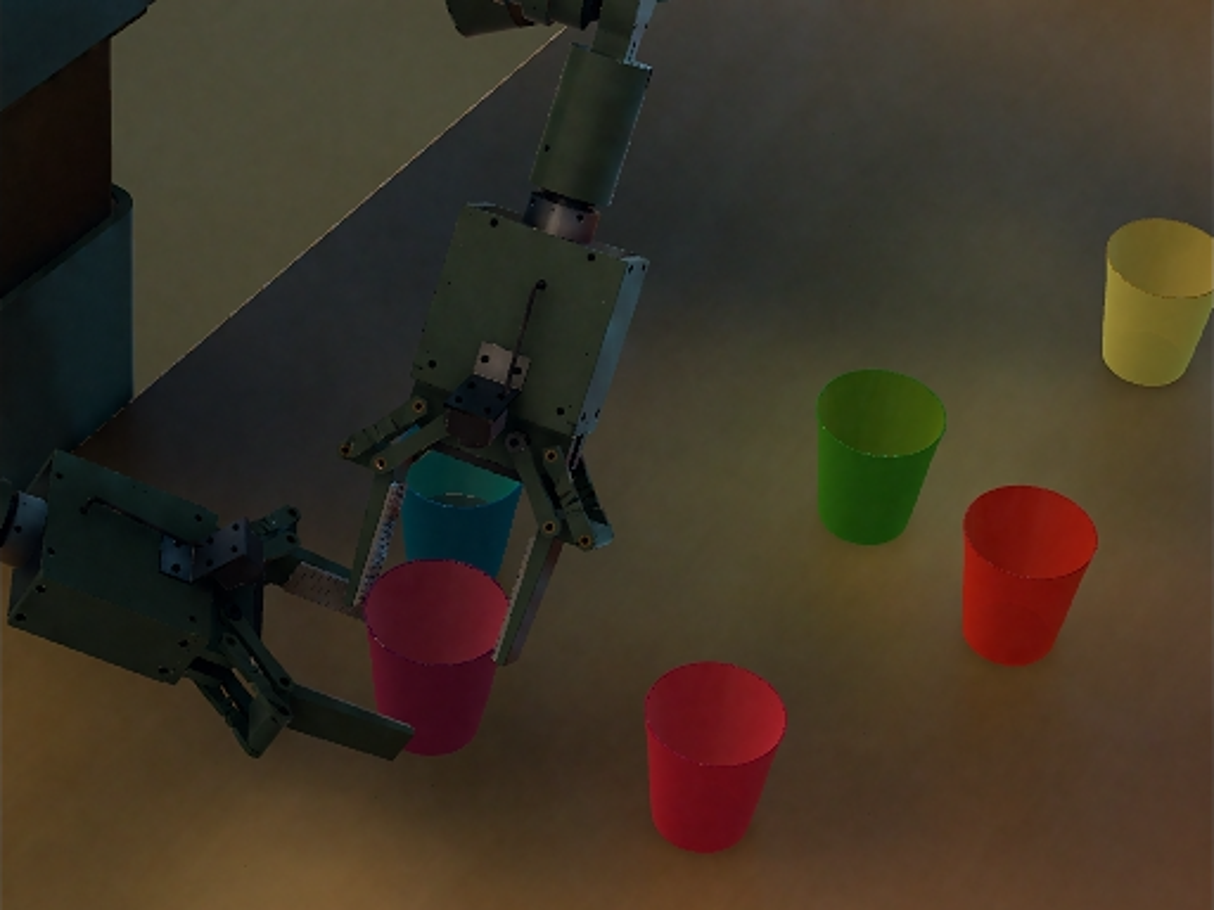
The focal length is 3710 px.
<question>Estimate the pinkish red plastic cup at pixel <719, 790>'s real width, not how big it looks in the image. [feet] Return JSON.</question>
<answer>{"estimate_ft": 0.2}</answer>
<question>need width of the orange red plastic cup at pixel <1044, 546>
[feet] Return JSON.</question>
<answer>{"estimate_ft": 0.2}</answer>
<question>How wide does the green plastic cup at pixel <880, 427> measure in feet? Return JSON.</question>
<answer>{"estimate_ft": 0.2}</answer>
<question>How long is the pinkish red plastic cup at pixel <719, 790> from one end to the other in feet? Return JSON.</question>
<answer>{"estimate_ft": 0.3}</answer>
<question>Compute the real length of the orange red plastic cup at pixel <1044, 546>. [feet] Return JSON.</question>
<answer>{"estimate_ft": 0.3}</answer>
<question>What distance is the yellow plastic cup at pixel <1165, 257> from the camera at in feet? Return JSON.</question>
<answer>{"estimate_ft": 7.7}</answer>
